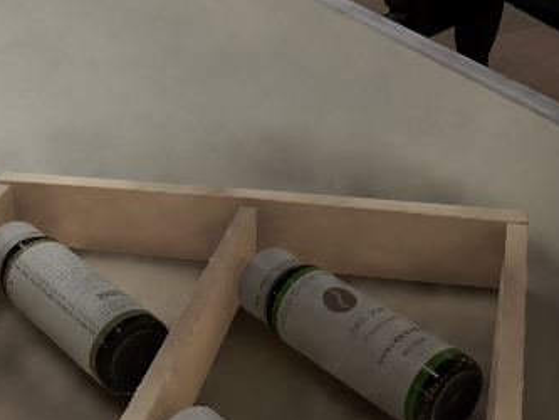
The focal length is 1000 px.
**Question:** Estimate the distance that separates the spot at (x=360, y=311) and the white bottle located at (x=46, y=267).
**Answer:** 0.096 m

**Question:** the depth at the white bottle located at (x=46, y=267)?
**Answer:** 0.298 m

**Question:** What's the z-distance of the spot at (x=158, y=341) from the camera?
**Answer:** 0.280 m

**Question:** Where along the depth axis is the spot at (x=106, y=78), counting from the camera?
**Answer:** 0.499 m

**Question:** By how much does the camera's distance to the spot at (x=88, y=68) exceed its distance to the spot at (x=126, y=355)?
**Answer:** 0.237 m

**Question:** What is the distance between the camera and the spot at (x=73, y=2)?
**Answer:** 0.610 m

